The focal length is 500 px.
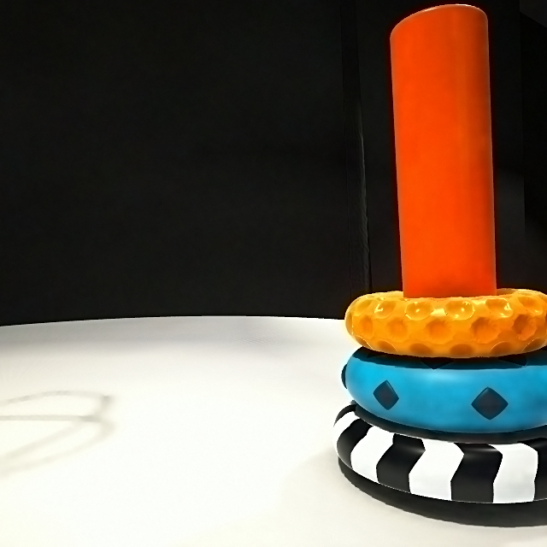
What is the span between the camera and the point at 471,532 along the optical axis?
166mm

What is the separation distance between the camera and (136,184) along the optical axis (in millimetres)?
1375

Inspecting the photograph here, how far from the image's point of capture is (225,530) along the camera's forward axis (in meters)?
0.172

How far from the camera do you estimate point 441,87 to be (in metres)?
0.199

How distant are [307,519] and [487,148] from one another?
0.526 feet

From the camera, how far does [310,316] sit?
1.785 metres

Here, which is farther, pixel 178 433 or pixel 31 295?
pixel 31 295

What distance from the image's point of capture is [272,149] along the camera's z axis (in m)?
1.676

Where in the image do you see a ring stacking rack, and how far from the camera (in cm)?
[446, 43], 19.8 cm

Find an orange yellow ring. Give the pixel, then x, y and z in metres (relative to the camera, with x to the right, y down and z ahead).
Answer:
[398, 323], at (0.048, 0.019, 0.189)

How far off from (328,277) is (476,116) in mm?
1649

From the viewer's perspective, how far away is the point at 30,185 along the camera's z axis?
3.958ft

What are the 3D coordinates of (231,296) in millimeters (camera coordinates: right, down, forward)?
(-134, 72, 1571)

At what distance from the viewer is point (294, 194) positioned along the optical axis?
68.43 inches

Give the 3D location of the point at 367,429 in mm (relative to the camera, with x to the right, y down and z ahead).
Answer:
(38, 62, 198)

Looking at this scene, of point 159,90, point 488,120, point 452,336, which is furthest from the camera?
point 159,90

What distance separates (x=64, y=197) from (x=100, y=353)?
869mm

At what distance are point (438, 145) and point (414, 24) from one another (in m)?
0.052

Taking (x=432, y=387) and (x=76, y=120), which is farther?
(x=76, y=120)
